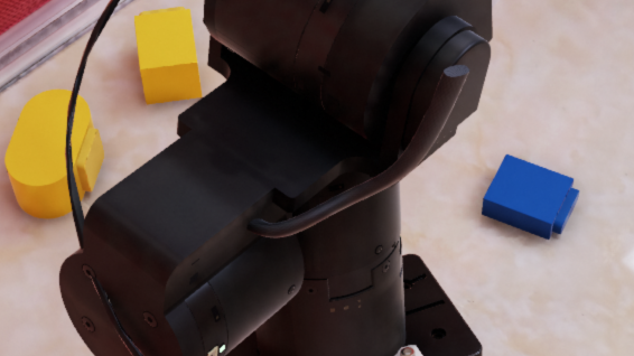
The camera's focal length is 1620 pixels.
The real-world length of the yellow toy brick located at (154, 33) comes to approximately 5 cm.
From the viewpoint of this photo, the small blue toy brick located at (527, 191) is 85 cm away.
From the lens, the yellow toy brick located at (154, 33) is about 90 cm away.
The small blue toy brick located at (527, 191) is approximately 5 cm in width.
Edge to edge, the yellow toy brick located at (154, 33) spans 3 cm.
